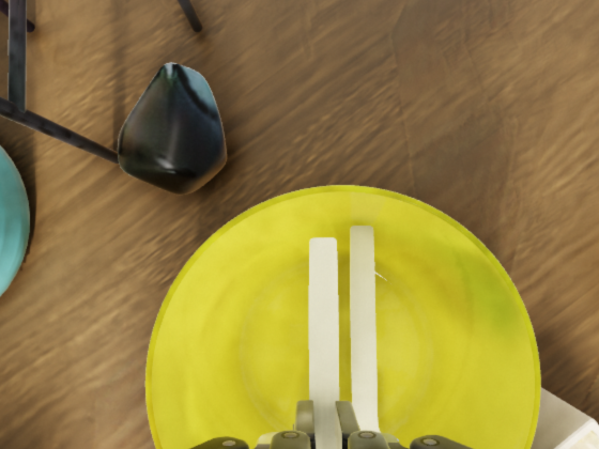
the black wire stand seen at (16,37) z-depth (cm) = 18.6
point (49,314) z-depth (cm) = 27.5
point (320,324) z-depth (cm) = 18.8
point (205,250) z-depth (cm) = 20.7
